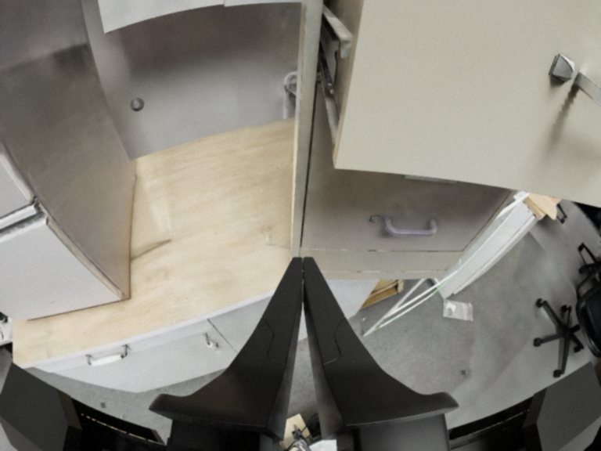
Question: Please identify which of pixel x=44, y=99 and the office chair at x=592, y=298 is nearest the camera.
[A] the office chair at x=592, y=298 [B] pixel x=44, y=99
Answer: [B] pixel x=44, y=99

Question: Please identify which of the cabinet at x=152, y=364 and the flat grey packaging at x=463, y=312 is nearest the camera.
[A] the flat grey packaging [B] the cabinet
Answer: [B] the cabinet

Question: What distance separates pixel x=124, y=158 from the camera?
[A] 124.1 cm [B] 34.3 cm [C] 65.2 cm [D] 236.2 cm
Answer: [C] 65.2 cm

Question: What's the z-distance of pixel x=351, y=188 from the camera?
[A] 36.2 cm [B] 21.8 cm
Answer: [A] 36.2 cm

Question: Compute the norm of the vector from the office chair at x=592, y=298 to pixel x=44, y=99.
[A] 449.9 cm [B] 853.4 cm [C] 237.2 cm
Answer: [C] 237.2 cm

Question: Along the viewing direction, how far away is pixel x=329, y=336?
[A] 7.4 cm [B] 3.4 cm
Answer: [A] 7.4 cm

